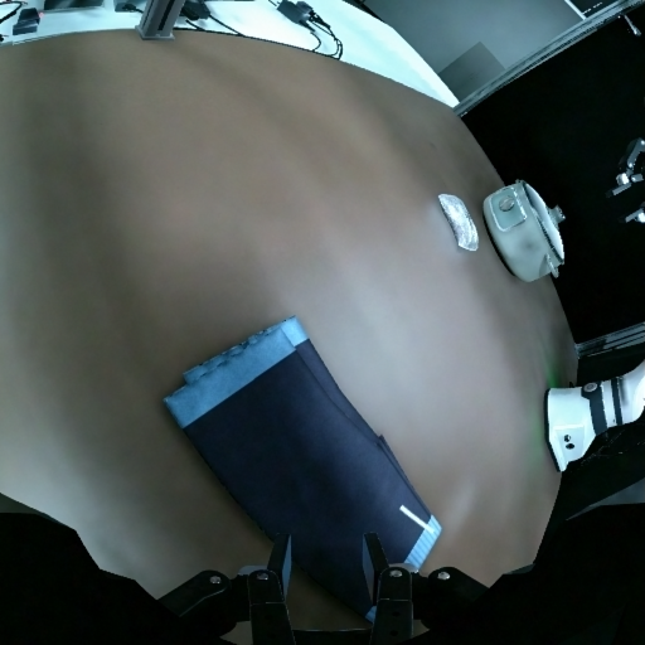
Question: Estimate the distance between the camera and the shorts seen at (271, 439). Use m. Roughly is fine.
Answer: about 0.24 m

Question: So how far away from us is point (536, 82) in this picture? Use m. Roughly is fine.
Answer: about 0.80 m

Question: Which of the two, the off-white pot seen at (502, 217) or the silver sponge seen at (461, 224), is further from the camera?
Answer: the off-white pot

